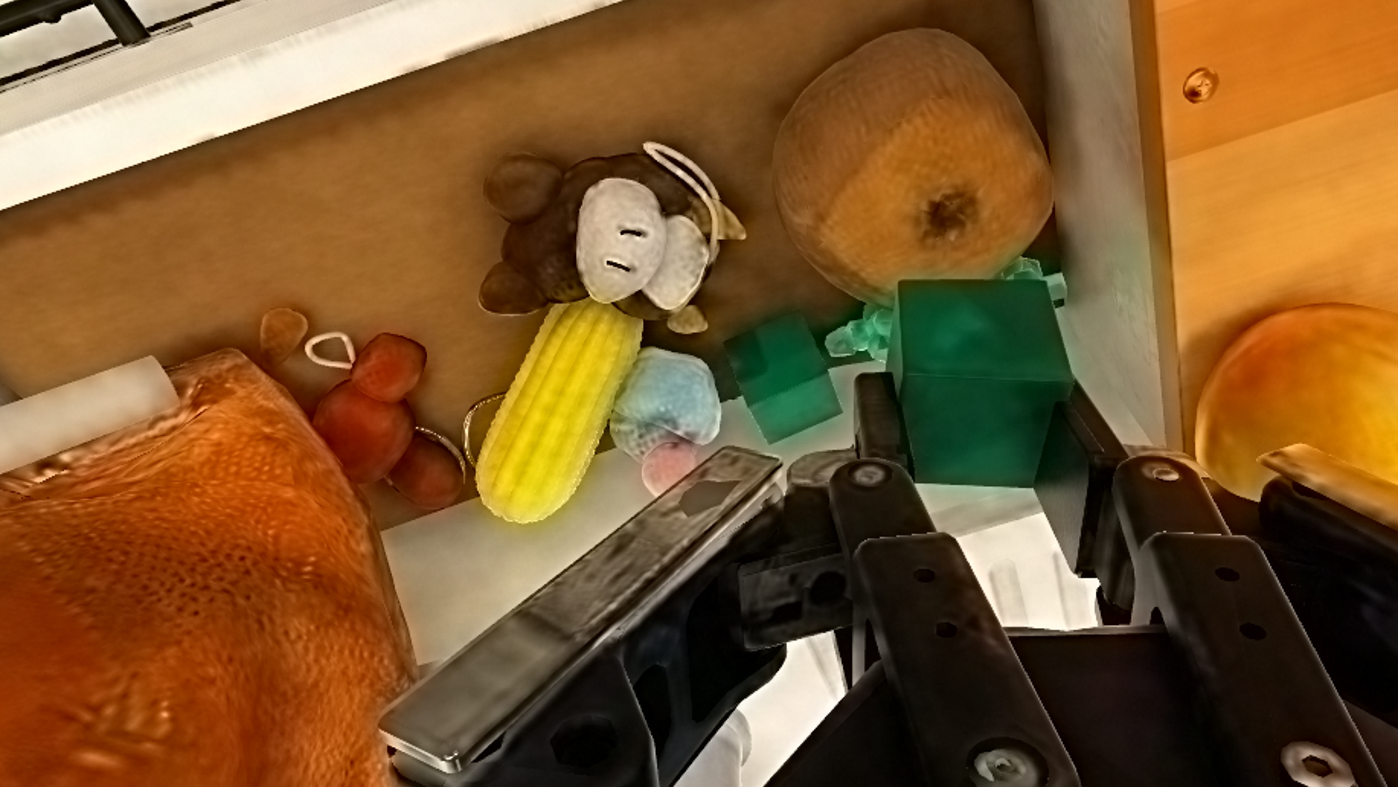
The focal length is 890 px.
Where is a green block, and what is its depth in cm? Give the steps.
Location: (967, 423)
Edge pixels: (979, 279), (979, 486)
Size in pixels = 486 − 279 = 207 px
True size ≈ 3.9 cm
Depth = focal length × true size / size in pixels = 890 × 3.9 / 207 = 16.8 cm
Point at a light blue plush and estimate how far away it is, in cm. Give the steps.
Location: (677, 392)
Edge pixels: (639, 463), (696, 358)
Size in pixels = √((696 − 639)² + (463 − 358)²) = 119 px
True size ≈ 3.8 cm
Depth = focal length × true size / size in pixels = 890 × 3.8 / 119 = 28.4 cm
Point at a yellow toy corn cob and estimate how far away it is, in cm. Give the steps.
Location: (552, 403)
Edge pixels: (509, 389), (603, 432)
Size in pixels = √((603 − 509)² + (432 − 389)²) = 103 px
True size ≈ 3.2 cm
Depth = focal length × true size / size in pixels = 890 × 3.2 / 103 = 27.7 cm
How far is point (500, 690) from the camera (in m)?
0.081
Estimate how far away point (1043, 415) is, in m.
0.155
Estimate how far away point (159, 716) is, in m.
0.183
